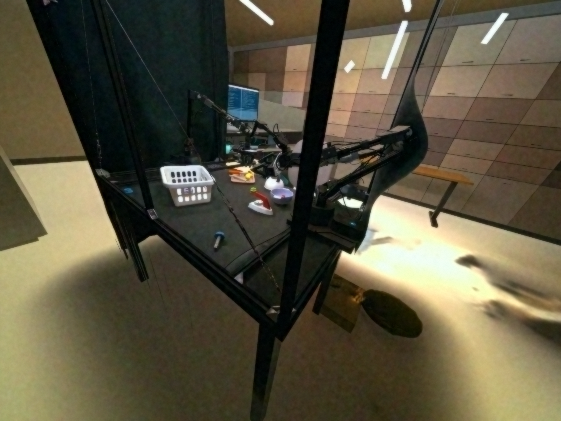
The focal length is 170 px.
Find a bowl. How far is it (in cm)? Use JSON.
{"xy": [281, 201], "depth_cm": 85.5}
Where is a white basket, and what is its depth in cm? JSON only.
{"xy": [197, 188], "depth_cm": 93.8}
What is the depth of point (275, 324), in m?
0.366
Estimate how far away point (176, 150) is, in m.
1.262
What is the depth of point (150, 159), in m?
1.127
